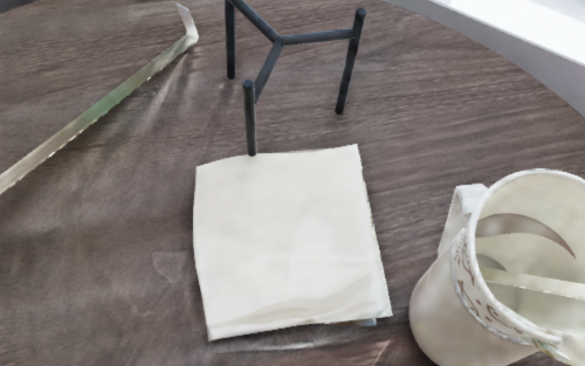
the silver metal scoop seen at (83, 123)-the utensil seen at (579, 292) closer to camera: the utensil
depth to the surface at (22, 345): 38.2 cm
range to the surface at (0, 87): 47.4 cm
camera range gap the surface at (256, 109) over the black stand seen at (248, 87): 12.9 cm
